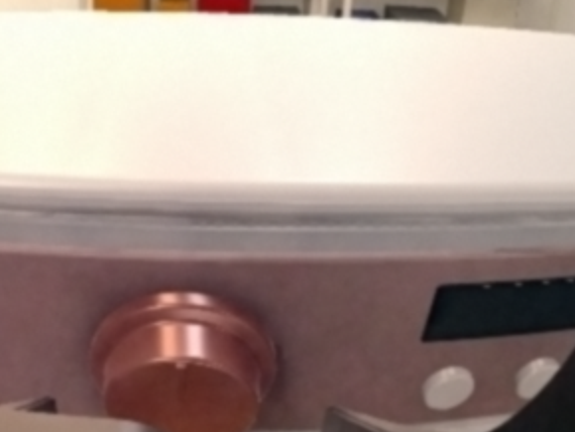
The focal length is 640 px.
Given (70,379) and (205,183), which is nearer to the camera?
(205,183)

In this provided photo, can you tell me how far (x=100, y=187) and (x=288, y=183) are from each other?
0.042 metres

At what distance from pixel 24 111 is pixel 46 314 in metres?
0.056

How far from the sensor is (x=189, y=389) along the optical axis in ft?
0.486

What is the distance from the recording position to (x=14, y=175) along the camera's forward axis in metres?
0.135

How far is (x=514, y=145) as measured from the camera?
0.170m

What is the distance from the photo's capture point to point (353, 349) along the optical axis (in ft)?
0.568

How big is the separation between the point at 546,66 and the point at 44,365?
8.17 inches

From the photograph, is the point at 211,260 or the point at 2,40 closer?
the point at 211,260

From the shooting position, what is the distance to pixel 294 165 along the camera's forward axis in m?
0.151

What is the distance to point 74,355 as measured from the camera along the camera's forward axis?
0.540ft

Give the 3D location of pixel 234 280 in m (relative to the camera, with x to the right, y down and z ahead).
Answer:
(-0.013, 0.016, 0.154)

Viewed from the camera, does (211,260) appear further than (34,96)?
No

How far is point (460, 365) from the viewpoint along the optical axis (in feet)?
0.601

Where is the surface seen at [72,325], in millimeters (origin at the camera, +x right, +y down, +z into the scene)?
(-55, 30, 158)

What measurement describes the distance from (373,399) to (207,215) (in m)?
0.083

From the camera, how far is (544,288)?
0.169m
